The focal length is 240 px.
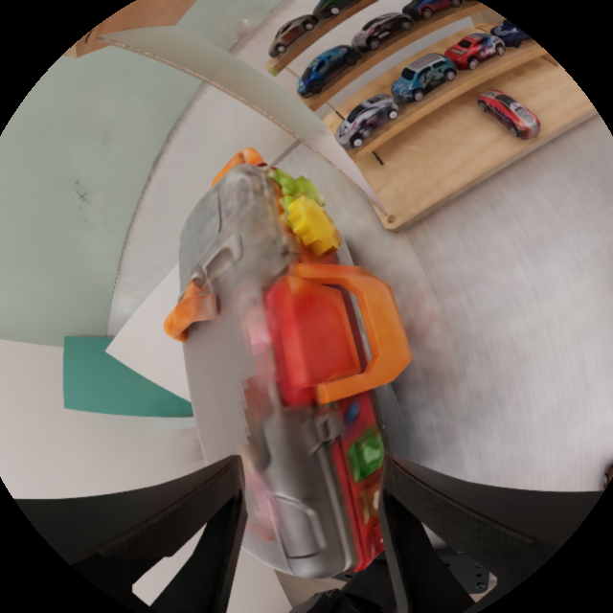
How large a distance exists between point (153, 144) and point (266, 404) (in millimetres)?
507

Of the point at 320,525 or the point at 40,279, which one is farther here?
the point at 40,279

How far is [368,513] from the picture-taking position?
3.36 inches

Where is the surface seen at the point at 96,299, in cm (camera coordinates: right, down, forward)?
(-80.0, -2.7, 67.5)

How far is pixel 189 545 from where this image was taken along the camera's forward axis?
2.880 feet

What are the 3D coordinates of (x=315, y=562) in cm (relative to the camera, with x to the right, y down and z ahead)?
(0.4, 11.8, 6.6)

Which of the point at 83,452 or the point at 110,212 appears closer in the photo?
the point at 110,212

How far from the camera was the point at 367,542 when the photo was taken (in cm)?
7.6

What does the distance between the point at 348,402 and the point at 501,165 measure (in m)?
0.21

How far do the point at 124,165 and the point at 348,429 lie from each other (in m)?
0.57

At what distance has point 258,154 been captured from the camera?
14.8cm

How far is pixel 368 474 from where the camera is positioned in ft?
0.30

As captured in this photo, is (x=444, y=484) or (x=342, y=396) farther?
(x=342, y=396)

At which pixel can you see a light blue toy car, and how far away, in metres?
(406, 85), 0.123 metres

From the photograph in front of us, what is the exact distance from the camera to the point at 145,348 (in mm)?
782

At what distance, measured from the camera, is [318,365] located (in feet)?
0.31

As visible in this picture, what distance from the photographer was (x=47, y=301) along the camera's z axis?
1.797 ft

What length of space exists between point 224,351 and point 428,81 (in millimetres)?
240
